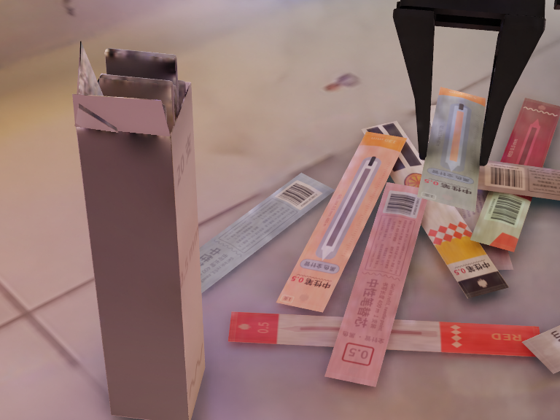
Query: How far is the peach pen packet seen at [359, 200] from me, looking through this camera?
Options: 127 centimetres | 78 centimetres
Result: 78 centimetres
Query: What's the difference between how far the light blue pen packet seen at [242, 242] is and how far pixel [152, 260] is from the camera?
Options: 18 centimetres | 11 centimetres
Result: 18 centimetres
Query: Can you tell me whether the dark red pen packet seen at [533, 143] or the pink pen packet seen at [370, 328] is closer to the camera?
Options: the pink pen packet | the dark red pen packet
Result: the pink pen packet
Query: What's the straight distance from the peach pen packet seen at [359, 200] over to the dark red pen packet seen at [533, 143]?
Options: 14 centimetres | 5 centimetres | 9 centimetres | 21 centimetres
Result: 14 centimetres
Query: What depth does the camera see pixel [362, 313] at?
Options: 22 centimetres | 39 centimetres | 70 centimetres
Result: 70 centimetres
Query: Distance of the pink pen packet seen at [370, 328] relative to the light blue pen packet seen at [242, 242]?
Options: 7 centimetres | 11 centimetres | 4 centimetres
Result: 11 centimetres
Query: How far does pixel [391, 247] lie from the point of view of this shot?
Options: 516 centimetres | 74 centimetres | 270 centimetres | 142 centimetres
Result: 74 centimetres
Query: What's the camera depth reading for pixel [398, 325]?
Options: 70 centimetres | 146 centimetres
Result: 70 centimetres
